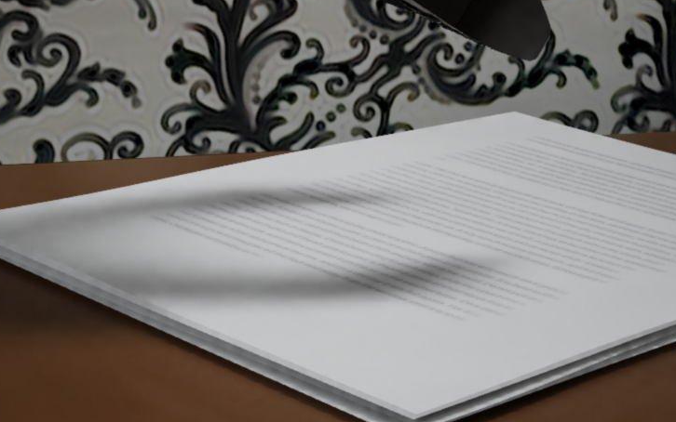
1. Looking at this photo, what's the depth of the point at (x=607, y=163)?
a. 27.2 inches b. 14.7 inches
a
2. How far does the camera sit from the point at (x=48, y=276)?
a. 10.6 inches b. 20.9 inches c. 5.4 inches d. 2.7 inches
b
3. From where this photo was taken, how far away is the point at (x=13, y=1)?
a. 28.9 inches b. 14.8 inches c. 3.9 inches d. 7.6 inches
a
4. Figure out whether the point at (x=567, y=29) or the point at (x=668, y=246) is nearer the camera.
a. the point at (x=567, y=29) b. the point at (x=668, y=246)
b
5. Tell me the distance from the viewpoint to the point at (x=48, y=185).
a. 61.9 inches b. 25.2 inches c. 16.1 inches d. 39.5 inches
b
